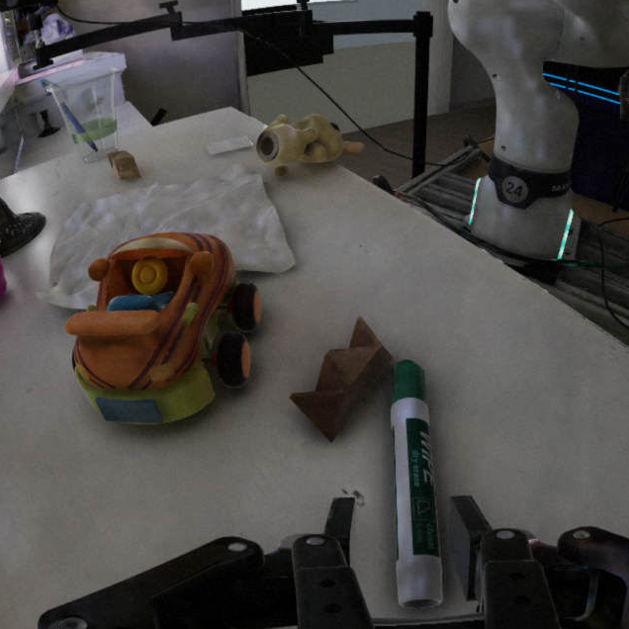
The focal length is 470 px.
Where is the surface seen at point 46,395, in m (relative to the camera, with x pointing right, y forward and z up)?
(-0.159, 0.247, -0.047)

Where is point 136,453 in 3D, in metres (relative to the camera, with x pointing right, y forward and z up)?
(-0.088, 0.215, -0.068)

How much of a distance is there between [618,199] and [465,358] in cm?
56.3

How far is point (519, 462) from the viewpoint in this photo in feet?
0.63

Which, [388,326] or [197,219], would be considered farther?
[197,219]

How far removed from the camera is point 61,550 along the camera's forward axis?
0.17m

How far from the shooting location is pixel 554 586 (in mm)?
89

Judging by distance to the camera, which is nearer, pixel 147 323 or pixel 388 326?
pixel 147 323

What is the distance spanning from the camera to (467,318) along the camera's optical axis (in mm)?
271

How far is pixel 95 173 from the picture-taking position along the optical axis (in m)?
0.51

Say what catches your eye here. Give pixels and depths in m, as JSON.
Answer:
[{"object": "yellow toy", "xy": [273, 145], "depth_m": 0.410}, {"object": "green whiteboard marker", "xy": [411, 452], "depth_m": 0.186}, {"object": "clear container", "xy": [82, 122], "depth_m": 0.499}, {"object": "orange toy car", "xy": [147, 349], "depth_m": 0.198}]

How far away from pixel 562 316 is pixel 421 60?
74.6 cm

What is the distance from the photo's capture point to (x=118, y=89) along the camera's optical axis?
1.63 metres

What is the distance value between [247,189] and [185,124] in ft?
0.97

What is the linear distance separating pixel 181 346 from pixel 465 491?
0.14m

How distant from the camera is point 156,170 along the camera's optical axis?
19.38 inches

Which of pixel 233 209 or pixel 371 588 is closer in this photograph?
pixel 371 588

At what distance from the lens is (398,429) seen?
0.20m
